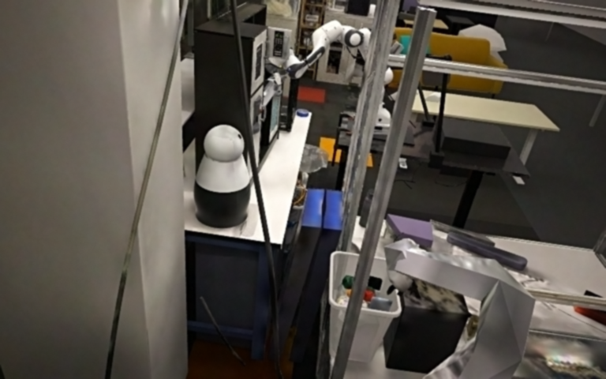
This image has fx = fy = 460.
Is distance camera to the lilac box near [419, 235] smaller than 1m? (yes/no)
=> No.
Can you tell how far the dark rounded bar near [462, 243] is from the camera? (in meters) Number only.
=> 2.61
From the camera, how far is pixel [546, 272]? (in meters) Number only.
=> 2.52
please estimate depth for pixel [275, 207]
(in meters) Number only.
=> 2.55
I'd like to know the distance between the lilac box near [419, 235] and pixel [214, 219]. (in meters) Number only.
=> 1.12
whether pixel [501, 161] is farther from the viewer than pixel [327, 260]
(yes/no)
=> Yes.
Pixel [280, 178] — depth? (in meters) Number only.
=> 2.84
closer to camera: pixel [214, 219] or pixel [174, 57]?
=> pixel [174, 57]
